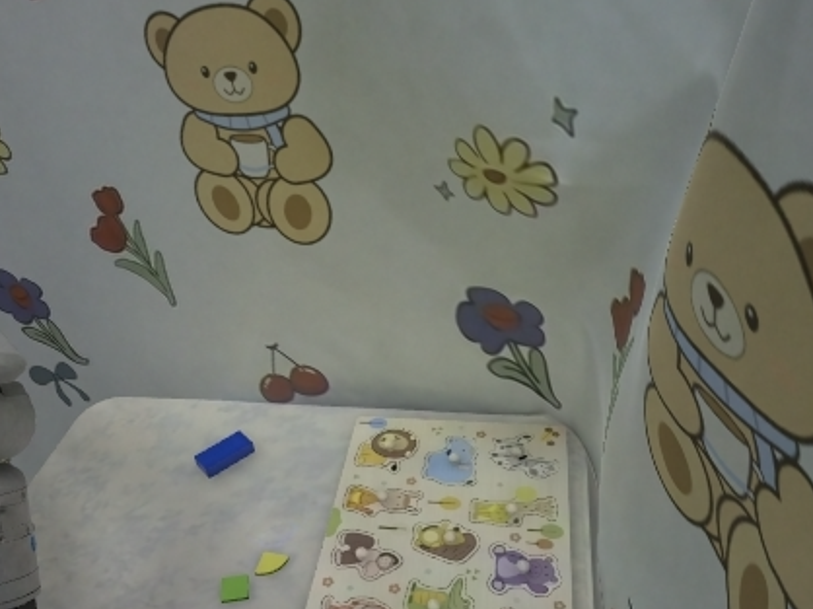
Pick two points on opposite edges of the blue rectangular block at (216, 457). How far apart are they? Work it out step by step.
Physical size: about 6.4 cm
Edge pixels: (199, 468), (249, 439)
Size in pixels = sqrt((249 - 199)^2 + (468 - 439)^2) = 58 px
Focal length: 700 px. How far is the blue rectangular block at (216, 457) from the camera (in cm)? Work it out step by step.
Distance = focal length * physical size / size in pixels = 700 * 6.4 / 58 = 77.2 cm
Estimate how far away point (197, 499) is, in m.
0.751
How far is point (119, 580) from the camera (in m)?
0.682
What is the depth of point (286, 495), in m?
0.736
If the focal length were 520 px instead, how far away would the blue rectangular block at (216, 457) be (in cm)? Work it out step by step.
Distance = focal length * physical size / size in pixels = 520 * 6.4 / 58 = 57.4 cm
